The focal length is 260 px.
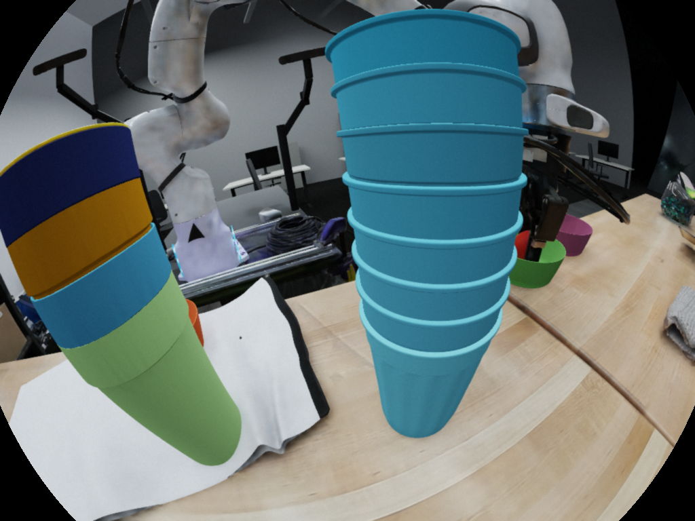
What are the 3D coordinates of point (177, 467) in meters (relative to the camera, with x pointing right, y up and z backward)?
(-0.143, -0.174, -0.135)

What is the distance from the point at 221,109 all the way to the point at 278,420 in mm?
550

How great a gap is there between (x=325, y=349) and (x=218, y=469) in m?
0.162

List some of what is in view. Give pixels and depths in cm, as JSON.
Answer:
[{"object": "orange cup", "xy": [73, 254], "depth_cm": 5.9}, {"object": "dark blue cup", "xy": [92, 153], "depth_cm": 6.0}, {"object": "light blue cup", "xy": [488, 204], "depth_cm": 6.8}]

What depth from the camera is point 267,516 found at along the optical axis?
11.0 centimetres

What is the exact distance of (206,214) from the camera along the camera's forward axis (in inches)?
18.65

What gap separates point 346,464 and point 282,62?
925mm

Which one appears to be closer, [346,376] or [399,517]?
[399,517]

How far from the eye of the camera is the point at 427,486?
0.124 m

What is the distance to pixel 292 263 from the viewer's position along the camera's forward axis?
1.773ft

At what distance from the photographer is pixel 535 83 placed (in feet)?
0.586

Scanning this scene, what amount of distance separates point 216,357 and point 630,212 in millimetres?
1166

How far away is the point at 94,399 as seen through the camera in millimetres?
174

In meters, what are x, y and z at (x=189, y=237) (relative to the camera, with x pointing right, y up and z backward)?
(-0.325, 0.047, -0.465)

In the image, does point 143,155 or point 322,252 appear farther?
point 322,252

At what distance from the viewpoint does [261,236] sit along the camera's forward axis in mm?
733

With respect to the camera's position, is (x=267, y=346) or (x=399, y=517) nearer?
(x=399, y=517)

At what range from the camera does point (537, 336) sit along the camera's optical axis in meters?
0.220
